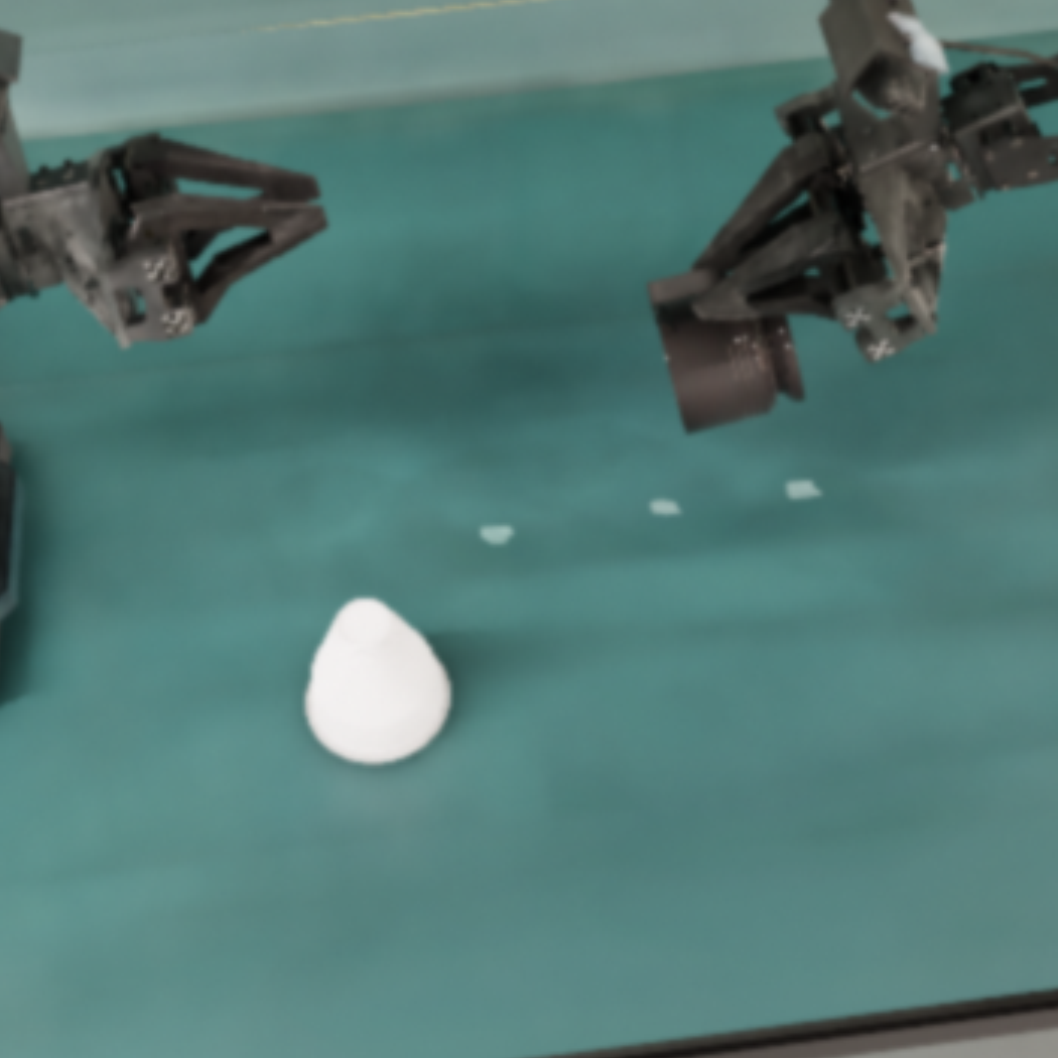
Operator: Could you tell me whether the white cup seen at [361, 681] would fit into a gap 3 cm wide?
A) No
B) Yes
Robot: A
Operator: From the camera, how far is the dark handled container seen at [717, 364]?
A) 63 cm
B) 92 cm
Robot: B
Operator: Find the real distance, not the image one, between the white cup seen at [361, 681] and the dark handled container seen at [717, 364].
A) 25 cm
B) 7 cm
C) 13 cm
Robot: A
